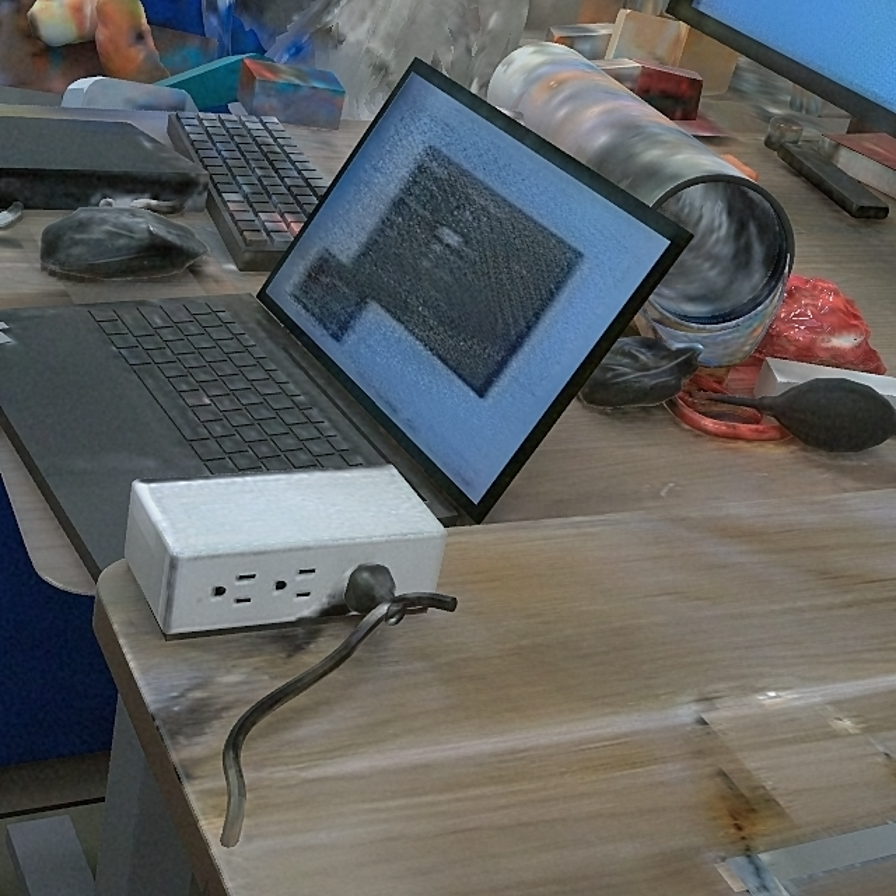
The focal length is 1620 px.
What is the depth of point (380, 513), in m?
0.784
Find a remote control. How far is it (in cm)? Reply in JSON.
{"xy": [829, 182], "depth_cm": 170.3}
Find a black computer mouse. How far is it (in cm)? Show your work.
Location: (126, 244)
Edge pixels: (40, 243), (205, 243)
Size in pixels = 205 − 40 = 165 px
Actual size ≈ 12.1 cm
Depth = focal length × actual size / size in pixels = 1620 × 12.1 / 165 = 118.8 cm
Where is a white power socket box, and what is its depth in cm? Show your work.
Location: (199, 527)
Edge pixels: (127, 561), (444, 542)
Size in pixels = √((444 − 127)² + (561 − 542)²) = 318 px
Actual size ≈ 15.1 cm
Depth = focal length × actual size / size in pixels = 1620 × 15.1 / 318 = 76.9 cm
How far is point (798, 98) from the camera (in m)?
2.046
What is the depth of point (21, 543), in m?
1.764
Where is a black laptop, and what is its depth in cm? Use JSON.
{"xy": [419, 290], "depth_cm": 104.5}
